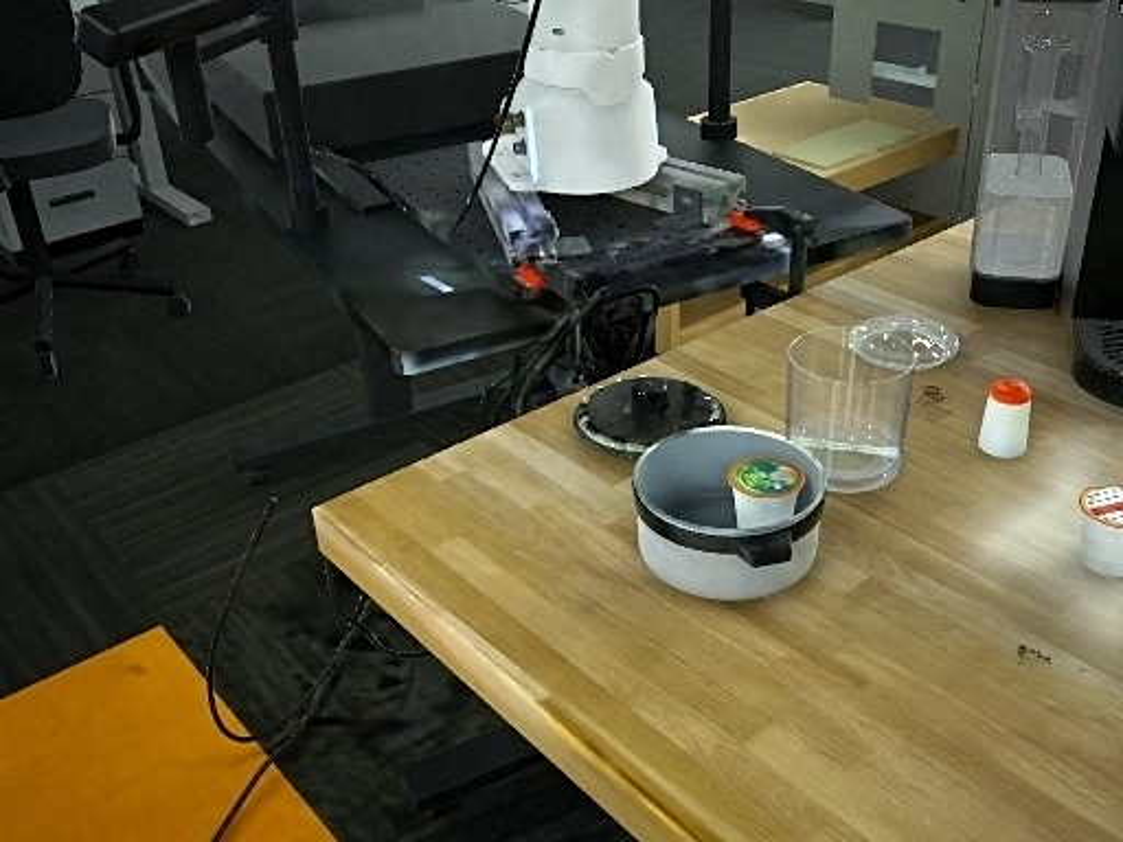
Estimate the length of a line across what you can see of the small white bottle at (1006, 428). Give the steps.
Physical size ~ 3.2 cm
Edges: (982, 426), (1028, 431)
Size in the image = sqrt((1028 - 982)**2 + (431 - 426)**2) = 46 px
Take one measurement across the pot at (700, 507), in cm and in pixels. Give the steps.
Physical size ~ 12.0 cm
Edges: (634, 494), (817, 529)
Size in the image = sqrt((817 - 634)**2 + (529 - 494)**2) = 186 px
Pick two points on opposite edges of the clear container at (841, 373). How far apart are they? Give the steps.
Physical size ~ 12.6 cm
Edges: (847, 493), (853, 327)
Size in the image = sqrt((853 - 847)**2 + (493 - 327)**2) = 166 px
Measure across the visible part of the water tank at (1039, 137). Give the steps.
Physical size ~ 7.9 cm
Edges: (987, 130), (1083, 144)
Size in the image = sqrt((1083 - 987)**2 + (144 - 130)**2) = 97 px
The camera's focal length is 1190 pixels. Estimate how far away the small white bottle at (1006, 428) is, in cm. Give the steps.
Distance from the camera = focal length * physical size / size in the image = 1190 * 3.2 / 46 = 82.8 cm
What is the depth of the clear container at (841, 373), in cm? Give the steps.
Distance from the camera = focal length * physical size / size in the image = 1190 * 12.6 / 166 = 90.3 cm
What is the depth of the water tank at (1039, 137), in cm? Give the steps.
Distance from the camera = focal length * physical size / size in the image = 1190 * 7.9 / 97 = 96.9 cm
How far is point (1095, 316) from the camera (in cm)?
102.0
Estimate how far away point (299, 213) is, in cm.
131.7
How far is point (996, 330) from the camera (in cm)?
107.5
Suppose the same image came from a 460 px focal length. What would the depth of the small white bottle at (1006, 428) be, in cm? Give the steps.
Distance from the camera = focal length * physical size / size in the image = 460 * 3.2 / 46 = 32.0 cm
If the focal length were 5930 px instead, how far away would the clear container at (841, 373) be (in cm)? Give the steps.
Distance from the camera = focal length * physical size / size in the image = 5930 * 12.6 / 166 = 450.1 cm
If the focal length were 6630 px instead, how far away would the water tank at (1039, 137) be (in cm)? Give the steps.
Distance from the camera = focal length * physical size / size in the image = 6630 * 7.9 / 97 = 540.0 cm
